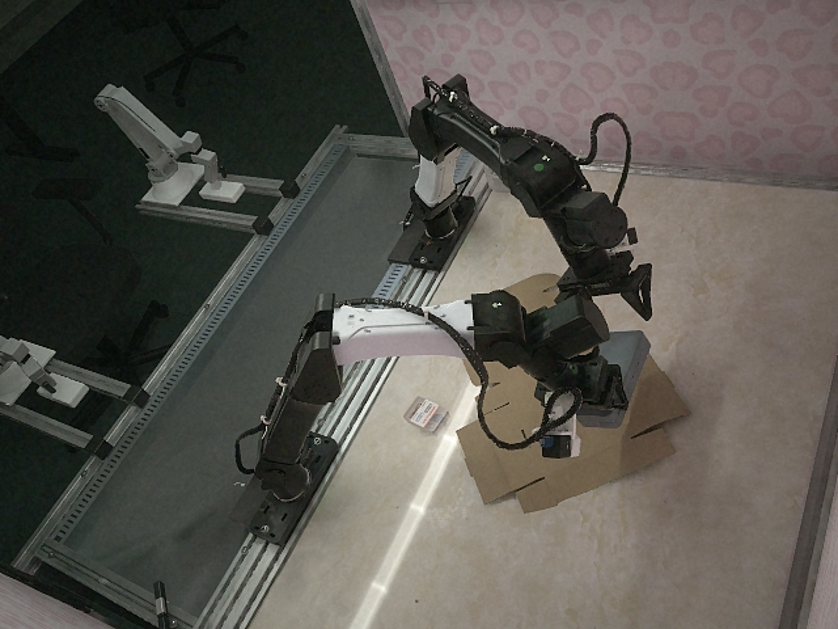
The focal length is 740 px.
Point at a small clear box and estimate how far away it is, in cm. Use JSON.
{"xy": [420, 414], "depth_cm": 128.6}
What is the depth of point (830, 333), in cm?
116.5
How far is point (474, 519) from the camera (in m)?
1.16
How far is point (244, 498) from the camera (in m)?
1.31
